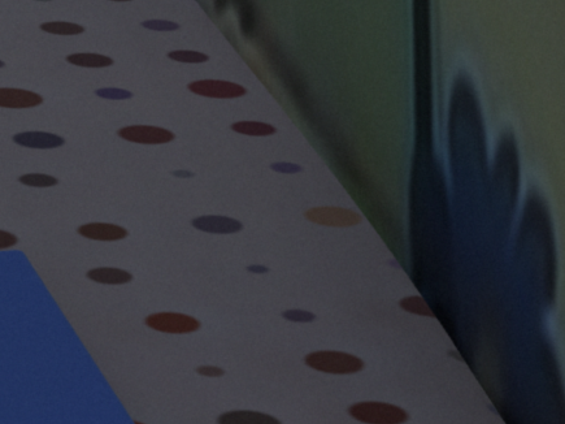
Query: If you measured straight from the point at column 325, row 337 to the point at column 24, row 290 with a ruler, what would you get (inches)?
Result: 1.8 inches
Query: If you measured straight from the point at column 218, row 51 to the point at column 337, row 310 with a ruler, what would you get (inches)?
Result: 4.6 inches
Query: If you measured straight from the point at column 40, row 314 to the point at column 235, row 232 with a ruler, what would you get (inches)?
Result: 3.0 inches
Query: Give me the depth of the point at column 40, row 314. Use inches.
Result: 18.9 inches
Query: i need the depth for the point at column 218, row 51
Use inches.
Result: 25.0 inches
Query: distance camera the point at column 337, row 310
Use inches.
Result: 20.7 inches
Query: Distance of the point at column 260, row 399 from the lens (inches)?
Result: 19.4 inches
